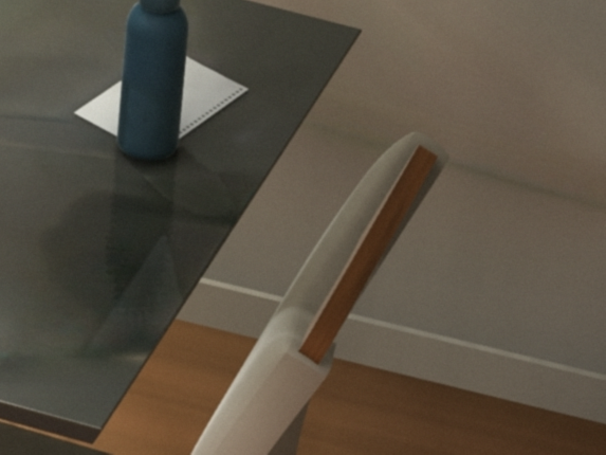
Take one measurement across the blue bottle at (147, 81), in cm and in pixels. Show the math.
Real size ≈ 6.9 cm
Edges: (121, 79), (183, 84)
Size in the image = √((183 − 121)² + (84 − 79)²) = 62 px
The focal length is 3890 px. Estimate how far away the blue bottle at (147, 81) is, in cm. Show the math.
Depth = focal length × real size ÷ size in the image = 3890 × 6.9 ÷ 62 = 432.9 cm
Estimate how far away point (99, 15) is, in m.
4.60
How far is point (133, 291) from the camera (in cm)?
411.7
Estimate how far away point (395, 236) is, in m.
4.04
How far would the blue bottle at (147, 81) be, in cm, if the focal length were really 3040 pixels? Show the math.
Depth = focal length × real size ÷ size in the image = 3040 × 6.9 ÷ 62 = 338.3 cm
